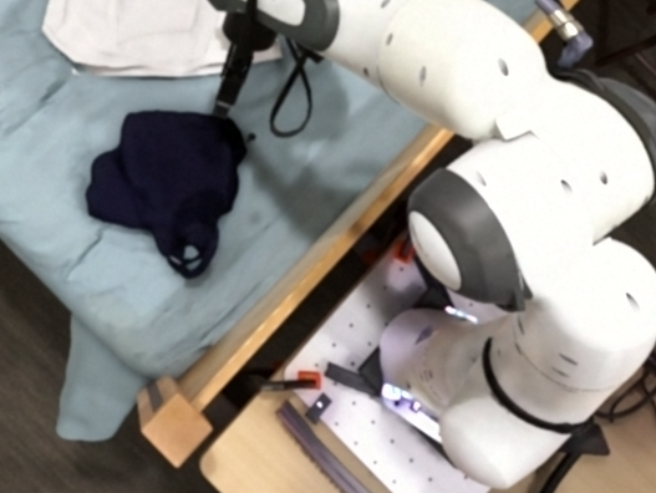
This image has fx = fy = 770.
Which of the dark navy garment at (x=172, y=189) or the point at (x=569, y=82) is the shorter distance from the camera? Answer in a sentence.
Pretty sure it's the point at (x=569, y=82).
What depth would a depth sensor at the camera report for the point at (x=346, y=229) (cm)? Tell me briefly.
Estimated at 106.5cm.
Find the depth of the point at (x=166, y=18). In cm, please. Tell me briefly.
Estimated at 115.0cm.
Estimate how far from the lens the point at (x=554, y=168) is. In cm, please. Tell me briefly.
About 57.0cm.
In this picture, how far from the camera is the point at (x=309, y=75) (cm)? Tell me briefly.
122.3cm or so.
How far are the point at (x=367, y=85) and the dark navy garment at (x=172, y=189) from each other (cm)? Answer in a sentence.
I'd say 36.8cm.
